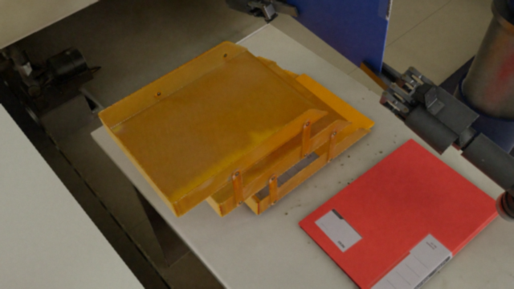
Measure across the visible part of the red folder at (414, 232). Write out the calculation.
True span ≈ 24.5 cm
Opposite edges: (361, 175), (444, 264)
Apparent span = sqrt((444 - 361)^2 + (264 - 175)^2) = 122 px
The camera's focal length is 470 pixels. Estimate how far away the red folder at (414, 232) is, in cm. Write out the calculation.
Depth = focal length * true span / apparent span = 470 * 24.5 / 122 = 94.4 cm
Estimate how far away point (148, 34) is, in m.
2.504
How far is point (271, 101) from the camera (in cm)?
92.9
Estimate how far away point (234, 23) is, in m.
2.538
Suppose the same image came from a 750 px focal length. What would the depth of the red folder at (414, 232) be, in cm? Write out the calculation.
Depth = focal length * true span / apparent span = 750 * 24.5 / 122 = 150.6 cm
